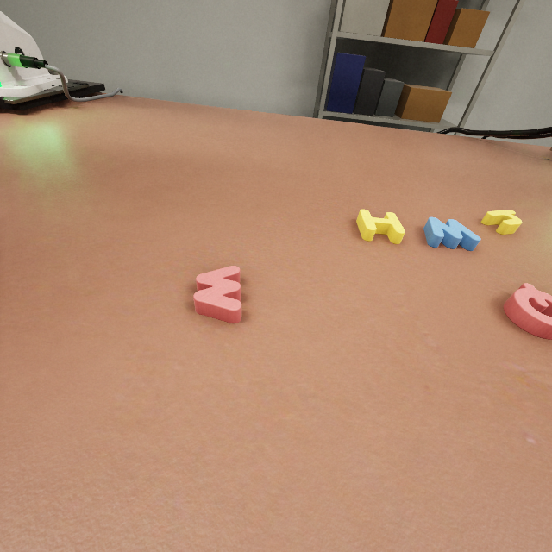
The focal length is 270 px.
how far past pixel <140, 410> is pixel <510, 320>, depth-wise -> 5.6 centimetres
How far away does pixel <397, 343> sit from the point where this was shot? -> 13.9 centimetres
What's the camera-distance offset of pixel <431, 197> beyond pixel <404, 379>? -> 16.6 centimetres
Could you tell me how far apart pixel <140, 410> and pixel <404, 379> really are? -> 11.2 centimetres
